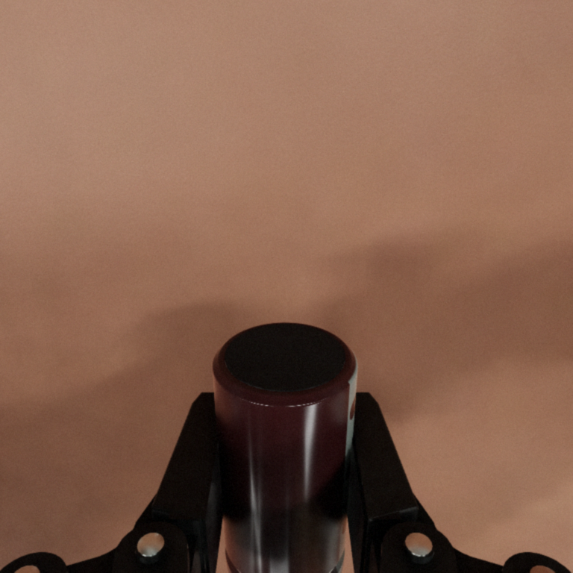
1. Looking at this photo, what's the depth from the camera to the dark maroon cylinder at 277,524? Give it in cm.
Somewhere near 11.3cm.
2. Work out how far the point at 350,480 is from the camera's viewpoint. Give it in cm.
Maybe 11.9cm.
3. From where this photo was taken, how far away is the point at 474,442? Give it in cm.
I'd say 18.5cm.
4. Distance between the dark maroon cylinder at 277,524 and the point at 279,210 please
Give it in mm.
About 81mm apart.
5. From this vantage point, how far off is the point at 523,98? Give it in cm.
Estimated at 13.8cm.
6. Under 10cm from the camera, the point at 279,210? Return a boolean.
False
